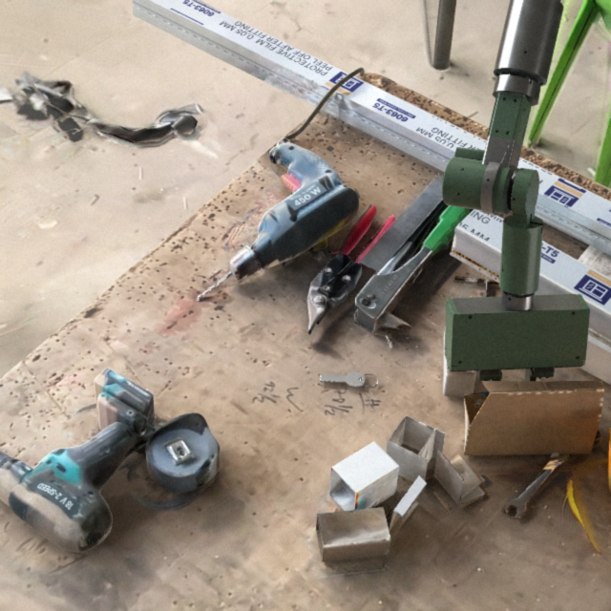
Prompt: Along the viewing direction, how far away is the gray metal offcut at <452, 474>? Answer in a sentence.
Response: The distance from the camera to the gray metal offcut at <452, 474> comes out to 1.72 meters.

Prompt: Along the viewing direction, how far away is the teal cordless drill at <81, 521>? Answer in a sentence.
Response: The distance from the camera to the teal cordless drill at <81, 521> comes out to 1.65 meters.

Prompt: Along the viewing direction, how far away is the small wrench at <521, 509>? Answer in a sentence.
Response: The distance from the camera to the small wrench at <521, 509> comes out to 1.73 meters.

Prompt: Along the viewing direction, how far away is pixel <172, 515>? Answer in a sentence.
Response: The distance from the camera to pixel <172, 515> comes out to 1.72 meters.

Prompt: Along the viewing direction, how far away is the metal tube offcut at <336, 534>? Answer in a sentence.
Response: The distance from the camera to the metal tube offcut at <336, 534> comes out to 1.67 meters.

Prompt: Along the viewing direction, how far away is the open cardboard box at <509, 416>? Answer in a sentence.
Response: The distance from the camera to the open cardboard box at <509, 416> comes out to 1.74 meters.

